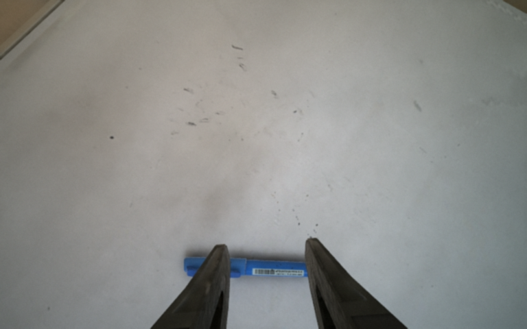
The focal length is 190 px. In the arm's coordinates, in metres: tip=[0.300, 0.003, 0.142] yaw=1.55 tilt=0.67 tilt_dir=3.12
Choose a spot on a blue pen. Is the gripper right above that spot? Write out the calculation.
Blue pen: pixel (290, 270)
Where the gripper would land: (266, 223)
Error right in the picture ≈ 0.019 m
Error up in the picture ≈ -0.039 m
Picture right, in the arm's axes = (cos(yaw), sin(yaw)) = (cos(1.55), sin(1.55)) = (0.021, 1.000)
Picture up, in the arm's axes = (-sin(yaw), cos(yaw)) = (-1.000, 0.021)
Move = error right × picture right + error up × picture up = 0.019 × (0.021, 1.000) + (-0.039) × (-1.000, 0.021) = (0.039, 0.018) m
New position = tip + move = (0.300, 0.003) + (0.039, 0.018) = (0.339, 0.021) m
Distance to move = √(0.039² + 0.018²) = 0.043 m
Lined up (within 0.02 m)? 0.043 ≥ 0.02, so no
